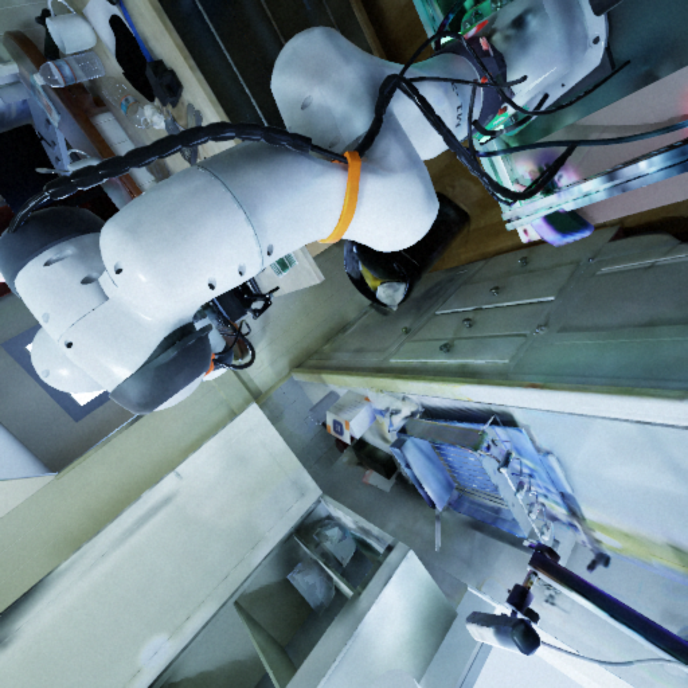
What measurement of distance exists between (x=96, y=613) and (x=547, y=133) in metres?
1.420

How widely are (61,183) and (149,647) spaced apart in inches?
47.19

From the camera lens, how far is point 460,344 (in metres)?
1.128

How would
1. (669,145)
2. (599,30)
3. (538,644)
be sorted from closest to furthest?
(538,644) → (599,30) → (669,145)

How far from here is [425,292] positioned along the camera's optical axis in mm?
1738

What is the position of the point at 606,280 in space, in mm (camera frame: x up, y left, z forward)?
(171, -703, 985)

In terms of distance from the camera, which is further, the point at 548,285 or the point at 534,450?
the point at 548,285

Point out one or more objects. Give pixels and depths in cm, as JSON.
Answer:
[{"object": "dish rack", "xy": [522, 515], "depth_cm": 93.3}]

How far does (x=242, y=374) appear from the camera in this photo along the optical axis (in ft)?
5.481

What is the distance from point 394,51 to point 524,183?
1.106m

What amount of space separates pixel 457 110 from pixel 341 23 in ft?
3.472

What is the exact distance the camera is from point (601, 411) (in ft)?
2.265

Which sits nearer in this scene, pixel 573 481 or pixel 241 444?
pixel 573 481

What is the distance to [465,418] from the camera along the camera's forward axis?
1.009 m

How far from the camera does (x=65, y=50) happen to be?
1.097 meters

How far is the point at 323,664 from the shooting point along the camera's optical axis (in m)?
0.790

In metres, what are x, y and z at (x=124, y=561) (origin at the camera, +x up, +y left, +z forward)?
(-0.560, 0.567, 0.950)

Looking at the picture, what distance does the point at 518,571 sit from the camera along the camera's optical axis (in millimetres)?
1020
